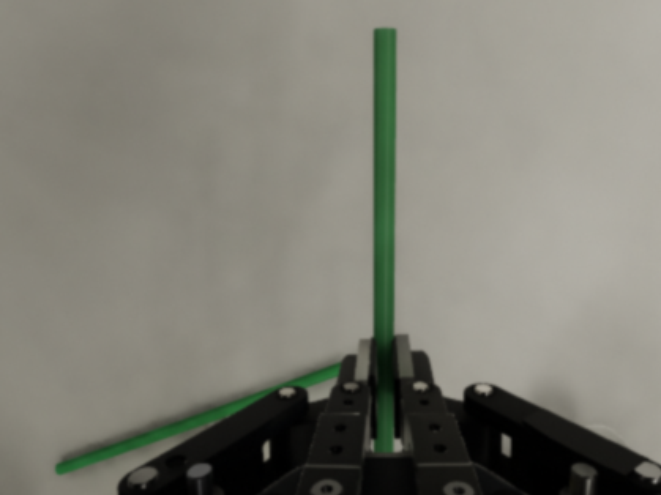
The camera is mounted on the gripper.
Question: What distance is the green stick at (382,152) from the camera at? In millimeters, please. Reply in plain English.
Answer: The estimated depth of the green stick at (382,152) from the camera is 183 millimeters.

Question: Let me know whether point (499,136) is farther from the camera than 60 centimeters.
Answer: nope

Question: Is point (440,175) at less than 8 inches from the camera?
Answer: nope

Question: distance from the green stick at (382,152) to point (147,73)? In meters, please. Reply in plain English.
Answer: The green stick at (382,152) and point (147,73) are 0.205 meters apart.

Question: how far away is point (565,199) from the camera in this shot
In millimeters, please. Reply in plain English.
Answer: Along the camera's viewing axis, point (565,199) is 319 millimeters out.

